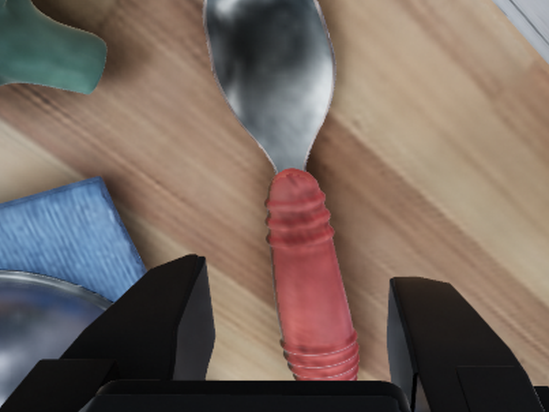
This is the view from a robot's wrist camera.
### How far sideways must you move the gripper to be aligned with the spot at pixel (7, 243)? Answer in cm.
8.4 centimeters to the left, more or less.

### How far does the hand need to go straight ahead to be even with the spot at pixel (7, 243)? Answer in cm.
2.4 centimeters forward.

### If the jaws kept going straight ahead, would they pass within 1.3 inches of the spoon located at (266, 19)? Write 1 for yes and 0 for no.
0

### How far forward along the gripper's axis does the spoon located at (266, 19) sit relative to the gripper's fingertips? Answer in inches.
1.2 inches forward.

